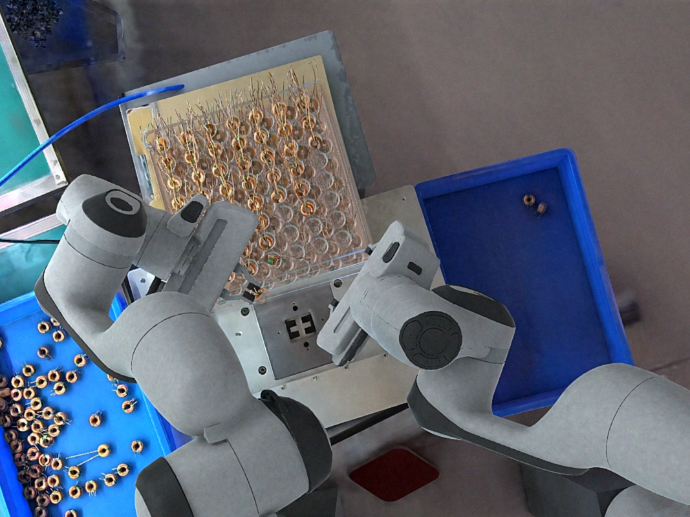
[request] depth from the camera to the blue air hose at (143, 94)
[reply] Roughly 1.655m
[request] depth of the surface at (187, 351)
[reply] Roughly 0.999m
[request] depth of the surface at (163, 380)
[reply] Roughly 0.992m
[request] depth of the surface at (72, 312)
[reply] Roughly 1.210m
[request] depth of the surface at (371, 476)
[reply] Roughly 2.256m
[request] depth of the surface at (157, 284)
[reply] Roughly 1.339m
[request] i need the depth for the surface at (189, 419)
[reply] Roughly 0.984m
